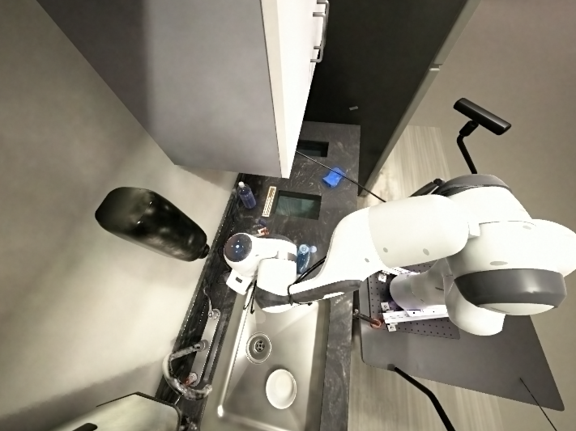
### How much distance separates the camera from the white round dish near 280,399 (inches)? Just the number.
29.2

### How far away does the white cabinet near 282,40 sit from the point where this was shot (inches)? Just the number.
10.0

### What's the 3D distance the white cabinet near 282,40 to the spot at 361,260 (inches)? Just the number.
13.1

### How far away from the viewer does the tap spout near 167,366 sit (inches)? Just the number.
18.3

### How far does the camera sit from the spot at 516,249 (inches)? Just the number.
9.8

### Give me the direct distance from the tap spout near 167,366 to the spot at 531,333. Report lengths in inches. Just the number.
53.2

